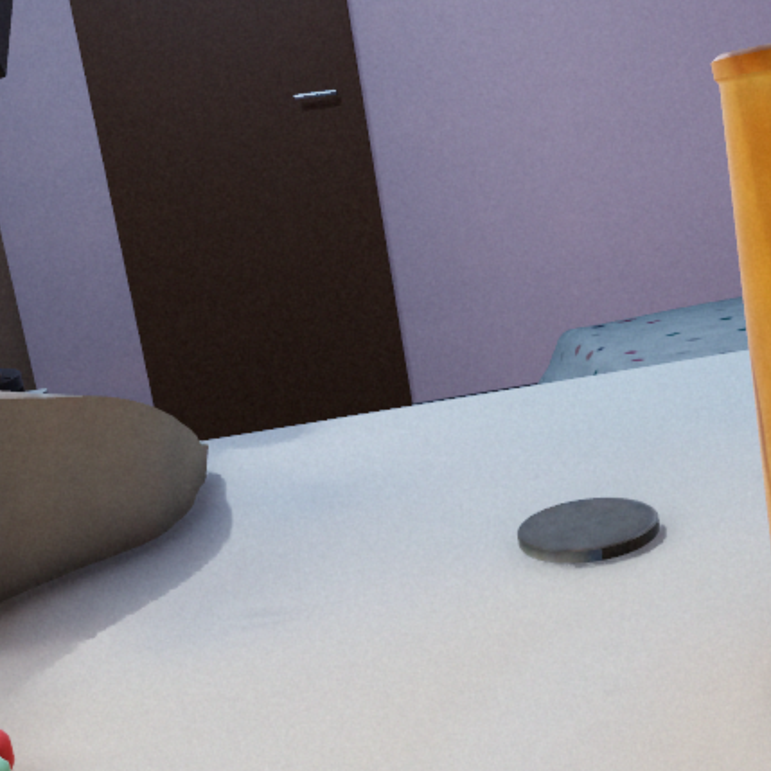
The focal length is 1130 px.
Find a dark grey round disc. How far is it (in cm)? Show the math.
Position in the image: (586, 543)
Opposite edges: (517, 536), (659, 523)
Size in the image = √((659 − 517)² + (536 − 523)²) = 143 px
Real size ≈ 4.1 cm
Distance from the camera = focal length × real size / size in the image = 1130 × 4.1 / 143 = 32.4 cm
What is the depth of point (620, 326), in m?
1.959
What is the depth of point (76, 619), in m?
0.320
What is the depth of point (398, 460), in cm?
43.3
